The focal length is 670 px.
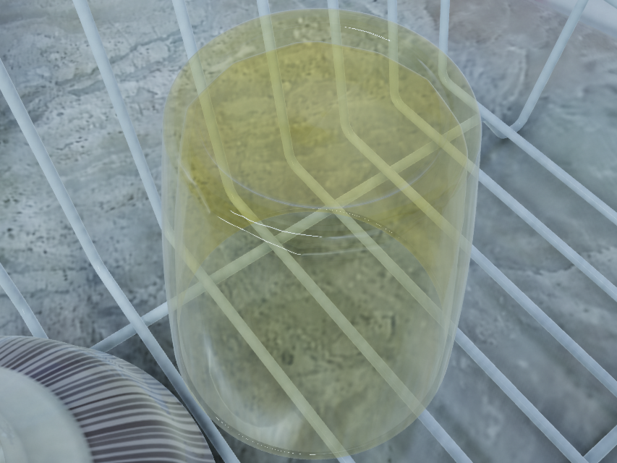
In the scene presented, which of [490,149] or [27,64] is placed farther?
[27,64]

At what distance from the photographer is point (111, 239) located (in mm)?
252

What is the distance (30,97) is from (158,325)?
0.13 m

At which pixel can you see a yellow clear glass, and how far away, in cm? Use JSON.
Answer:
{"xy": [342, 218], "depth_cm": 11.5}

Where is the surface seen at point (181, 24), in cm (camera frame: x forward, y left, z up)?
(18.5, 3.5, 5.7)

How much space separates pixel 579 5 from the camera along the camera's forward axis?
24.2cm

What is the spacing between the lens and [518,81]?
0.30 metres

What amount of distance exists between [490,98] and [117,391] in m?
0.21

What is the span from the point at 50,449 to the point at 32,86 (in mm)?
207

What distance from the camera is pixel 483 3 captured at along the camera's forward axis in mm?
335

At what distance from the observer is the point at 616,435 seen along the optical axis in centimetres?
19.3

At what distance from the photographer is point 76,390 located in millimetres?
151

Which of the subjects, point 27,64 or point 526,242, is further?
point 27,64

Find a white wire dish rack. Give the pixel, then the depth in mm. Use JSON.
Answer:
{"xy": [145, 334], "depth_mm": 201}

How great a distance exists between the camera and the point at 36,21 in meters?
0.32

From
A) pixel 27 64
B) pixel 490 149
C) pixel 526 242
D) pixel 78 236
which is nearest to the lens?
pixel 78 236

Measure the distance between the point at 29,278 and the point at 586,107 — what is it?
240 mm

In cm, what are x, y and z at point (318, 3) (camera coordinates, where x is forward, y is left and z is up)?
(33.3, -0.5, 11.2)

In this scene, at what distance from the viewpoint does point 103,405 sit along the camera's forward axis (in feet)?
0.50
